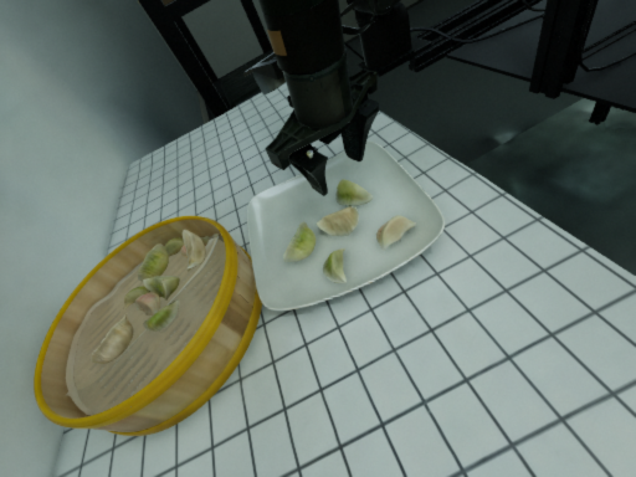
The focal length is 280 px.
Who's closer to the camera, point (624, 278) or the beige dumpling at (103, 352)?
point (624, 278)
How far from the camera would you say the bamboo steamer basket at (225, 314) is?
about 29.1 cm
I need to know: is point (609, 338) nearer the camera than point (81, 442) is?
yes
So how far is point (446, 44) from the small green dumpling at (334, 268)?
about 57.9 cm
